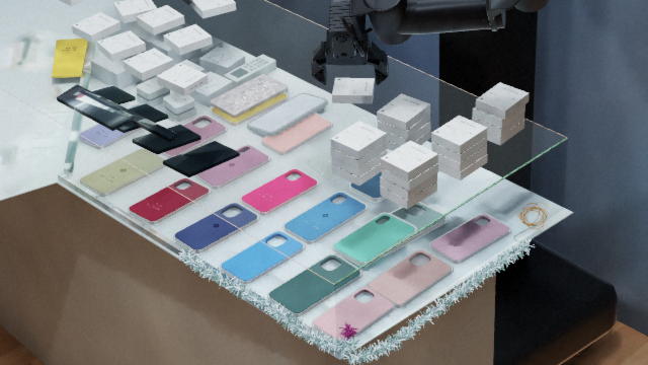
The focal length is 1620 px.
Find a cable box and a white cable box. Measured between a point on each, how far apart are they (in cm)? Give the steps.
Cable box: pixel (366, 168), depth ≈ 296.4 cm
White cable box: pixel (354, 89), depth ≈ 321.6 cm
Offset across the image ≈ 16.0 cm
Depth offset = 321.6 − 296.4 = 25.2 cm
Distance = √(offset across the image² + depth offset²) = √(16.0² + 25.2²) = 29.9 cm
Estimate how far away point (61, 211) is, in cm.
361.2
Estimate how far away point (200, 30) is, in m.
3.442
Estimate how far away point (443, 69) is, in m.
3.660
